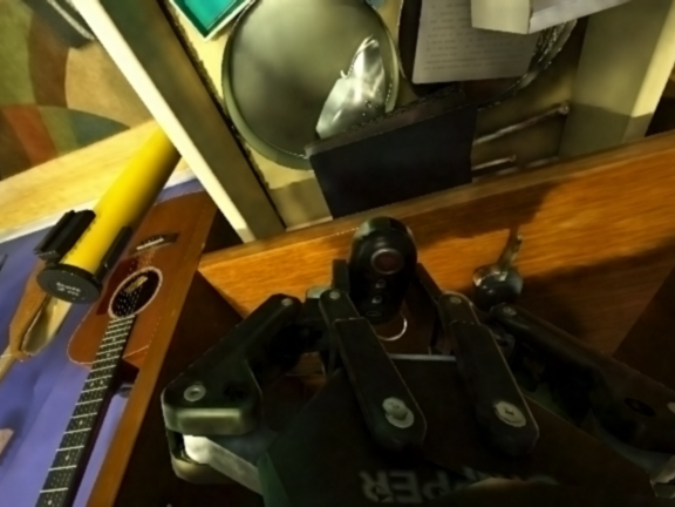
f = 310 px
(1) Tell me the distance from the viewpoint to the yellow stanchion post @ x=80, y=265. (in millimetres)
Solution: 350 mm
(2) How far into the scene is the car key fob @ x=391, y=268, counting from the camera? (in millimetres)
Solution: 145 mm
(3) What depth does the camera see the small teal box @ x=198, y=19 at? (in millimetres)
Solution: 213 mm
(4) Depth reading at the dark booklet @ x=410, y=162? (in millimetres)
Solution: 254 mm
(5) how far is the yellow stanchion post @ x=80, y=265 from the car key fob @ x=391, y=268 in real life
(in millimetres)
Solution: 386 mm
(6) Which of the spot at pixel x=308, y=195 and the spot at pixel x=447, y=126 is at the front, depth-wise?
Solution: The spot at pixel x=447, y=126
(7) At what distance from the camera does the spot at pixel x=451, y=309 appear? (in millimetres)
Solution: 120 mm
